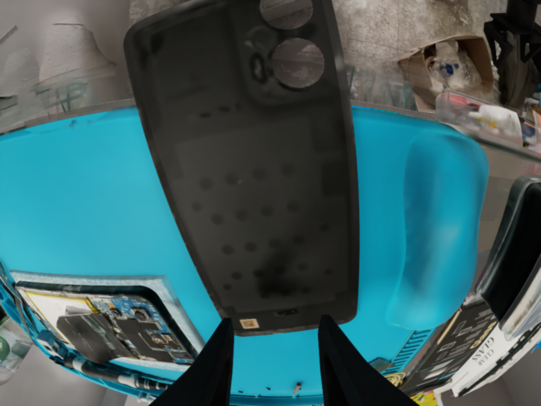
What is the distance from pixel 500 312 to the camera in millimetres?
98

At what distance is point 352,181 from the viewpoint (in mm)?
91

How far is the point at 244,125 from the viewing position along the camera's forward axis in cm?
8.3

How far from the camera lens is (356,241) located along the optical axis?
103mm

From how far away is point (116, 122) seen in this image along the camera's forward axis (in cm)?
8.3

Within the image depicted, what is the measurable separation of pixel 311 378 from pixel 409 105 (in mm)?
1308

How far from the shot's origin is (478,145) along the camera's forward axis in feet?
0.274

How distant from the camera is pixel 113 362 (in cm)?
17.9

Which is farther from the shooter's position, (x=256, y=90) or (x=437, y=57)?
(x=437, y=57)

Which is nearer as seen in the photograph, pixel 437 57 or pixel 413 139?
pixel 413 139

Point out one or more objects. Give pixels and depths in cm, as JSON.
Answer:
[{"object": "black glass protector box", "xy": [467, 334], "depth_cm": 14.6}, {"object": "black phone back panel", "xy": [291, 241], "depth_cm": 10.4}, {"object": "cardboard box", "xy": [400, 81], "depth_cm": 106.4}]

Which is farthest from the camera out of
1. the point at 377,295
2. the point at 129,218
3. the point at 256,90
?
the point at 377,295

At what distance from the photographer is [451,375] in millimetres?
190

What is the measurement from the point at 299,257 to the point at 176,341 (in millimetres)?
96

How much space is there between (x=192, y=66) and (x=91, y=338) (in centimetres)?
18.8

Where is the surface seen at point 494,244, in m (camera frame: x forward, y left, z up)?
(0.112, -0.145, -0.027)

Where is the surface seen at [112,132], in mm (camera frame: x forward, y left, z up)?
(85, 65, 29)

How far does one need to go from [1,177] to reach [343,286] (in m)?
0.224
